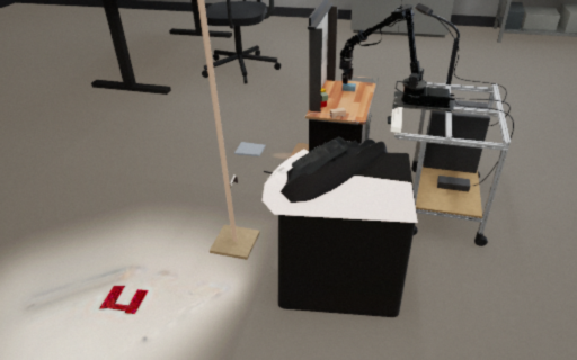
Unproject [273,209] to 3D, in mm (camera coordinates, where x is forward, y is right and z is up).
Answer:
(1505, -50, -99)

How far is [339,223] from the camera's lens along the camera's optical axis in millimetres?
1490

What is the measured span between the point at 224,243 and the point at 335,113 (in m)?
0.765

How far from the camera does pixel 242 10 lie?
11.404 feet

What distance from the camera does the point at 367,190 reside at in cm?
157.5

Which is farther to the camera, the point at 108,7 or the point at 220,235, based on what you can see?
the point at 108,7

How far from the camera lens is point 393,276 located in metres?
1.603

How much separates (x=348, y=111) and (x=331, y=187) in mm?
504

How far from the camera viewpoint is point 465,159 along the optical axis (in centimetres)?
215.3

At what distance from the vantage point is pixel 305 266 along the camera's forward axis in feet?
5.335

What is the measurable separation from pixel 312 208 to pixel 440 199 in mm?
798

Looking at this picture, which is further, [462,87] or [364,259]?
[462,87]

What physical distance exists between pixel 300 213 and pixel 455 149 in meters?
1.022

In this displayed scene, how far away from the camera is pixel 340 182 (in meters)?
1.603

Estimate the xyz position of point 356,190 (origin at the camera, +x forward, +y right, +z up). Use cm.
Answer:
(157.7, 23.6, -3.7)

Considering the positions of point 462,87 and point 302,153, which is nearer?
point 302,153

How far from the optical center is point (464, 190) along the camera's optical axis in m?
2.068

